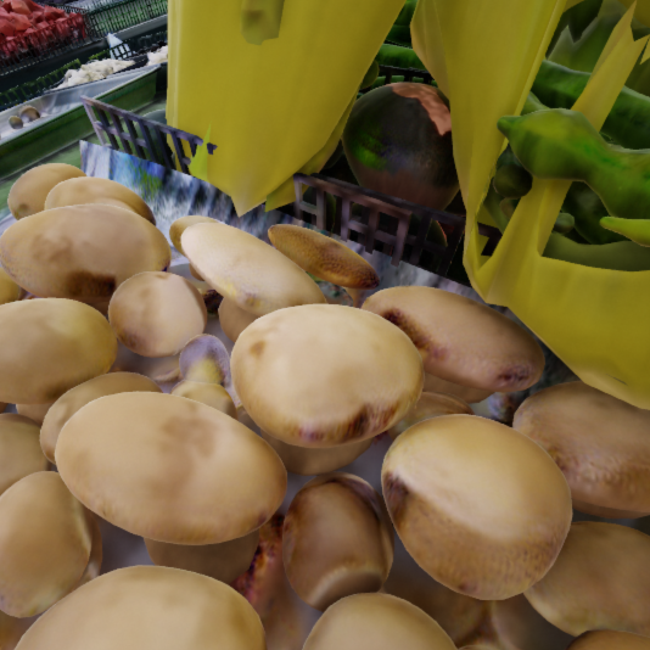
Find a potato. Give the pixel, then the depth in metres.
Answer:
(516,527), 0.157 metres

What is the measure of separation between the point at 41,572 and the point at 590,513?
28.7 centimetres

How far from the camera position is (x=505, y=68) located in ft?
0.685

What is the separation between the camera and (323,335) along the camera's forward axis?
193 mm

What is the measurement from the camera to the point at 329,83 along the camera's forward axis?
0.758 ft

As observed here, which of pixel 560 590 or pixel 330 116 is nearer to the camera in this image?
pixel 560 590

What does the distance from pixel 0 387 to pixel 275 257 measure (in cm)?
18.2

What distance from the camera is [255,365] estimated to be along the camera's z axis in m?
0.187

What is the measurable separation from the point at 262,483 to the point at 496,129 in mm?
224

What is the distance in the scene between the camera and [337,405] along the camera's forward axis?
182 mm

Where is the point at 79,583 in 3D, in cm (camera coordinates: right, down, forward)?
(-12.5, 13.0, 18.0)

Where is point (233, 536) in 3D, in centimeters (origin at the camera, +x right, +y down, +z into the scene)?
(-4.1, 9.0, 16.2)

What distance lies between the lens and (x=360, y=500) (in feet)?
0.686

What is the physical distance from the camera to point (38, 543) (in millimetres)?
154

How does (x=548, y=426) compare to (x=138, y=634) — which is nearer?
(x=138, y=634)

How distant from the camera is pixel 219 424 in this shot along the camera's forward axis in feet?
0.586

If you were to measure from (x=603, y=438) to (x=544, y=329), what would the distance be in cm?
6.0

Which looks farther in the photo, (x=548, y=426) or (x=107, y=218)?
(x=107, y=218)
